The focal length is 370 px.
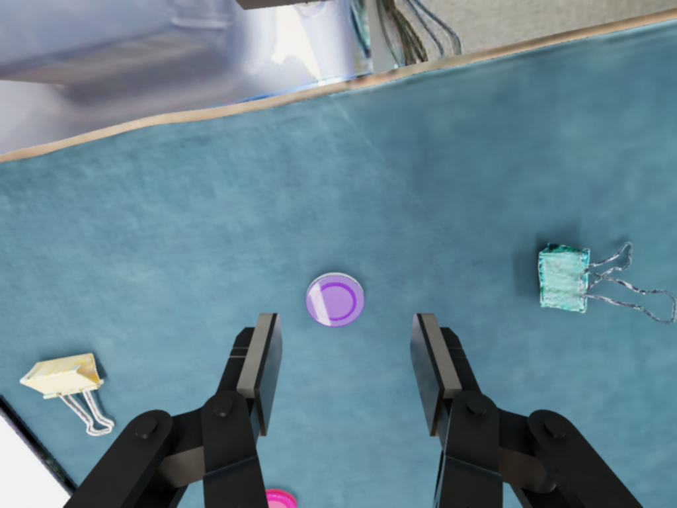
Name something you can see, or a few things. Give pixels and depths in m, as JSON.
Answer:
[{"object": "teal binder clip", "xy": [569, 286], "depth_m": 0.182}, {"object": "yellow binder clip", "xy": [81, 368], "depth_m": 0.211}, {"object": "purple magnet", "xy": [342, 307], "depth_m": 0.193}]

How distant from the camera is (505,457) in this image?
0.320 ft

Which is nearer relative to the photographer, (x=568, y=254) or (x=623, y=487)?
(x=623, y=487)

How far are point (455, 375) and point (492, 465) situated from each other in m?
0.028

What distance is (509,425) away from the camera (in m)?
0.102

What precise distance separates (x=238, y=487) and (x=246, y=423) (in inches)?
0.77

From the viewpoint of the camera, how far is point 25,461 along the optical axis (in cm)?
23.4

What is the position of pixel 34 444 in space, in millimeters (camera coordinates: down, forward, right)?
(118, 230, -188)

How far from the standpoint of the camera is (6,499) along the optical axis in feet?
0.809

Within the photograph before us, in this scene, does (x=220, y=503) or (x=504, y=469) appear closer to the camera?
(x=220, y=503)

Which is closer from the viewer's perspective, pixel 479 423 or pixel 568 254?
pixel 479 423

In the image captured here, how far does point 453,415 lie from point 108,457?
0.086 meters

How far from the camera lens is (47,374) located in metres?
0.198

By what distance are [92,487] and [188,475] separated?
0.078 feet

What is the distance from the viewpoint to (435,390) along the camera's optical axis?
112mm

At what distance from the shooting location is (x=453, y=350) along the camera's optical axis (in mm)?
126

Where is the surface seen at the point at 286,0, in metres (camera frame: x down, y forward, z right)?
(-0.286, 0.421, -0.059)

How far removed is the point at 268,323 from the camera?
0.434ft
